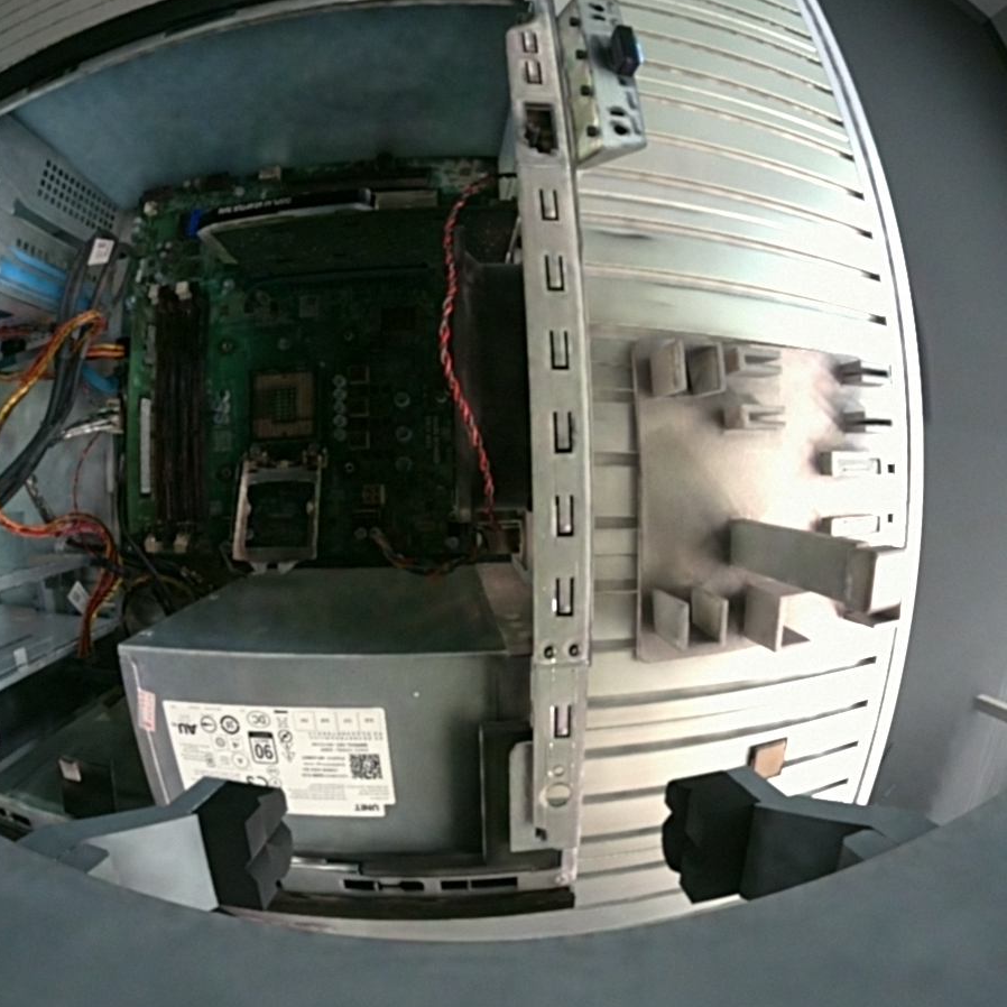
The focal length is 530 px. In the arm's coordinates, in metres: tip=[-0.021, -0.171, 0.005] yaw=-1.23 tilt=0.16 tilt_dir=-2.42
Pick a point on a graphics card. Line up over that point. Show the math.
Graphics card: at (251, 225)
Spot straight below the gripper: (460, 673)
Gap right in the image ≈ -0.092 m
Gap up in the image ≈ 0.178 m
Image right, in the arm's axes = (cos(yaw), sin(yaw)) = (cos(-1.23), sin(-1.23)) = (0.334, -0.942)
Image up, in the arm's axes = (-sin(yaw), cos(yaw)) = (0.942, 0.334)
Move = gap right · image right + gap up · image up = -0.092 · (0.334, -0.942) + 0.178 · (0.942, 0.334) = (0.137, 0.146) m
Goal = tip + move = (-0.021, -0.171) + (0.137, 0.146) = (0.116, -0.025) m
Length of the move = √(0.137² + 0.146²) = 0.200 m
Lined up before the move (within 0.02 m)? 0.200 ≥ 0.02, so no
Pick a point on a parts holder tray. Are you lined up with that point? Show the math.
Parts holder tray: at (717, 564)
Spot straight below the gripper: (460, 673)
Gap right in the image ≈ 0.171 m
Gap up in the image ≈ -0.002 m
Image right, in the arm's axes = (cos(yaw), sin(yaw)) = (cos(-1.23), sin(-1.23)) = (0.334, -0.942)
Image up, in the arm's axes = (-sin(yaw), cos(yaw)) = (0.942, 0.334)
Move = gap right · image right + gap up · image up = 0.171 · (0.334, -0.942) + (-0.002) · (0.942, 0.334) = (0.055, -0.162) m
Goal = tip + move = (-0.021, -0.171) + (0.055, -0.162) = (0.034, -0.333) m
Length of the move = √(0.055² + (-0.162)²) = 0.171 m
Lined up (within 0.02 m)? 0.171 ≥ 0.02, so no
